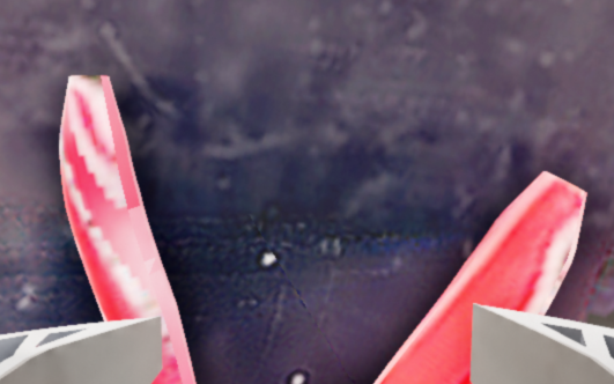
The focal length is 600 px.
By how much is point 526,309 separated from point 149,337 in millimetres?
76

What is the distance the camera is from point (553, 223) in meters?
0.124

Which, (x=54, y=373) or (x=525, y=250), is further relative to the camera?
(x=525, y=250)

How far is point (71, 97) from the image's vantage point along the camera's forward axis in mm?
123

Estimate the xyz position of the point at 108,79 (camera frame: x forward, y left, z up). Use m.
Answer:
(0.125, 0.041, 0.023)

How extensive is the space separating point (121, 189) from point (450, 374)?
79 mm

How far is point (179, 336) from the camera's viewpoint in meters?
0.131

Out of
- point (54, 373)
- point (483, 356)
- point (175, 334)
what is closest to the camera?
point (54, 373)

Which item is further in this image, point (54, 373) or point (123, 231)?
point (123, 231)

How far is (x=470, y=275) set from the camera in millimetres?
127

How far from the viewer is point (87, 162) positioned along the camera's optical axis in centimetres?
12.2

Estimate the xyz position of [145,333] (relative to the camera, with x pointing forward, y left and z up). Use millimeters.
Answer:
(110, 29, -26)

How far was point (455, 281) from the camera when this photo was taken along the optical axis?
0.427 ft

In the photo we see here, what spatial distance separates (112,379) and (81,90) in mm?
58

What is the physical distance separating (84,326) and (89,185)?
3.2cm

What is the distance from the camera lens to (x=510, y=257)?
0.124 m

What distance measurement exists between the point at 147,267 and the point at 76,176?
2.4 centimetres

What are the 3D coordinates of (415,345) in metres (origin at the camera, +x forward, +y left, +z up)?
(0.130, -0.024, -0.033)

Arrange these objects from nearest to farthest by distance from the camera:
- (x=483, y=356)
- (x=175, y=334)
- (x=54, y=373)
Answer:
(x=54, y=373), (x=483, y=356), (x=175, y=334)

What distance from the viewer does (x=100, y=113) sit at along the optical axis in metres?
0.123

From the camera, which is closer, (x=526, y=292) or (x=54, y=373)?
(x=54, y=373)

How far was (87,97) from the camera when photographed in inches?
4.81
